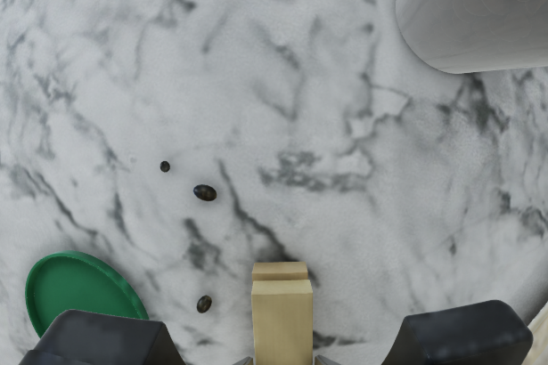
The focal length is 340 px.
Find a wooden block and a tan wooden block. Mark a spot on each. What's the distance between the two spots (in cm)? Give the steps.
Wooden block: at (288, 322), depth ≈ 12.9 cm
Tan wooden block: at (269, 268), depth ≈ 15.0 cm
Offset in the image plane ≈ 1.9 cm
Depth offset = 15.0 - 12.9 = 2.1 cm
Total distance = √(offset in the image plane² + depth offset²) = √(1.9² + 2.1²) = 2.8 cm
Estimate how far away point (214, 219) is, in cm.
15.9
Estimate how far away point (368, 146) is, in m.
0.159
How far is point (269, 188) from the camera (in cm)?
15.9
